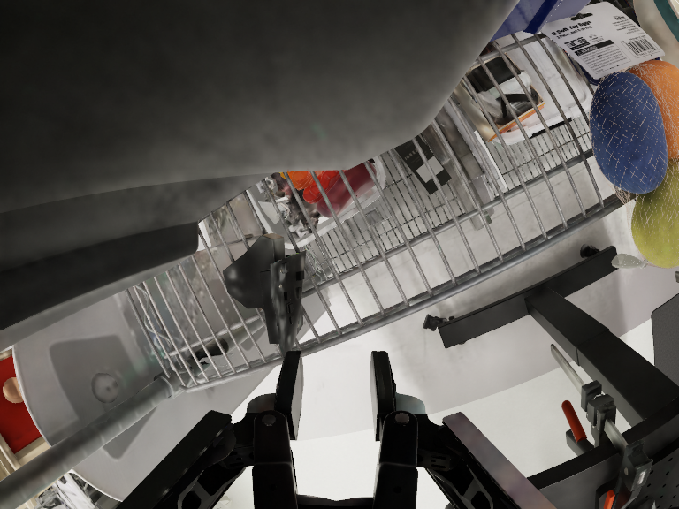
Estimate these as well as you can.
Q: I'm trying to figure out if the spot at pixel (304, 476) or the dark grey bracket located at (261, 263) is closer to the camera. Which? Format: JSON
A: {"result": "dark grey bracket located at (261, 263)"}
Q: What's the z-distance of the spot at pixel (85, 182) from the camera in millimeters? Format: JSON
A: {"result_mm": 41}
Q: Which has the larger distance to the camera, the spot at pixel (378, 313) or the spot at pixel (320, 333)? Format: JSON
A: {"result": "spot at pixel (320, 333)"}
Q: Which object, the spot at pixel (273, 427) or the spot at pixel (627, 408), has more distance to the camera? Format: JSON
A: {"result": "spot at pixel (627, 408)"}
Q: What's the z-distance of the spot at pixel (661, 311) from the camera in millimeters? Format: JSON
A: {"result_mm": 740}
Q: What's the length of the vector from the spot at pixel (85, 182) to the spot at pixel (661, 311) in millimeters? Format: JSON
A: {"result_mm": 1438}
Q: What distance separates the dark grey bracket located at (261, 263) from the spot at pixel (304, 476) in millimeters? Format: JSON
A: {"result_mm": 1387}
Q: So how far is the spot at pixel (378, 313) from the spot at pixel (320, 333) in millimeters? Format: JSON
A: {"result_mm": 835}
